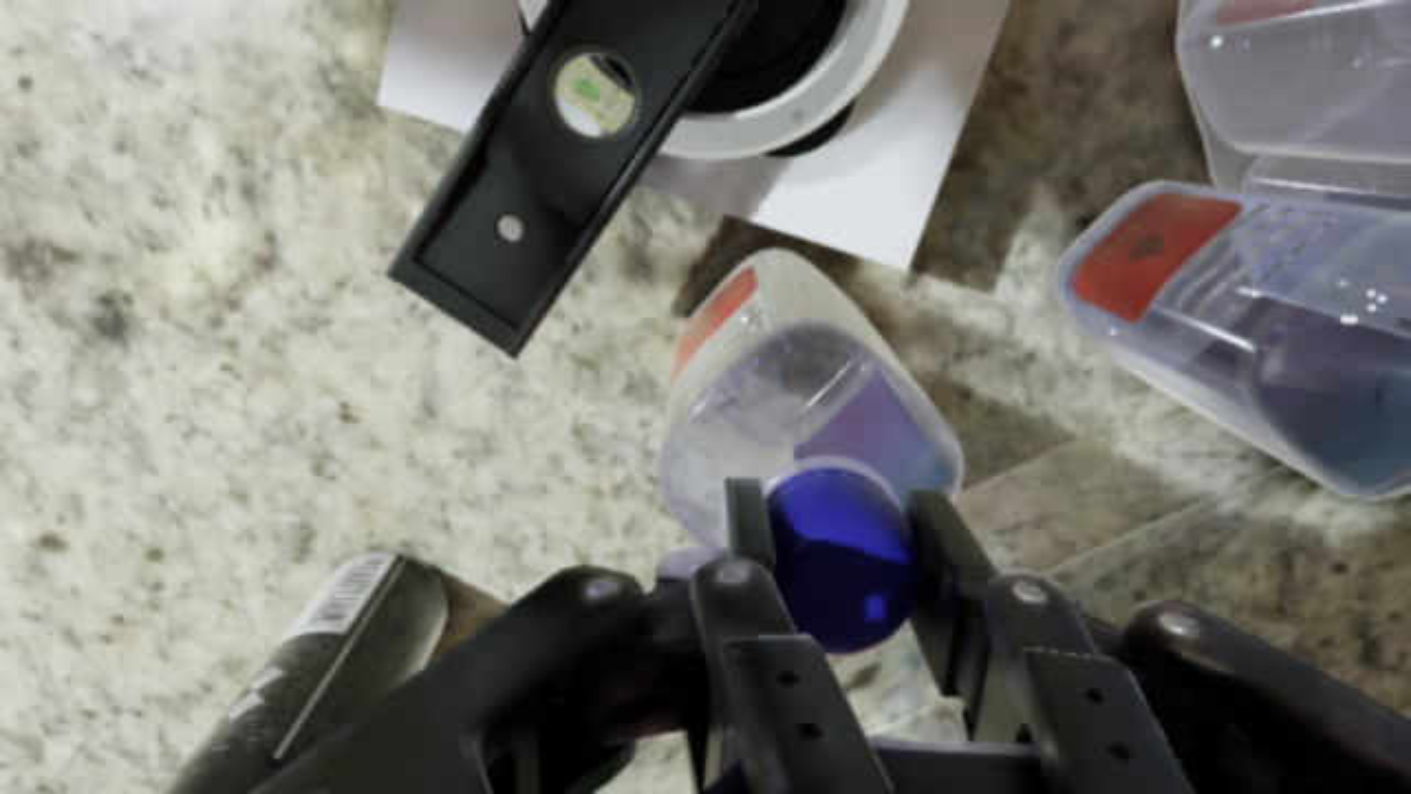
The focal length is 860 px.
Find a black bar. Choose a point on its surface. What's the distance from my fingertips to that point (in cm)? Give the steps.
Where the fingertips would meet: pixel (827, 526), depth ≈ 17.0 cm
Black bar: pixel (673, 47), depth ≈ 20.0 cm
Forward = object depth − fingertip depth = 20.0 − 17.0 = 3.0 cm
Right of the fingertips ≈ -3.1 cm
Down from the fingertips ≈ -10.6 cm
Total distance = √(forward² + right² + down²) = √(3.0² + (-3.1)² + (-10.6)²) = 11.4 cm
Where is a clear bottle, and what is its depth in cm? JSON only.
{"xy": [1304, 349], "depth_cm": 20.1}
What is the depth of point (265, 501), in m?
0.36
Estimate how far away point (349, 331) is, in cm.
33.4
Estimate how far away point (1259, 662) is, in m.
0.11
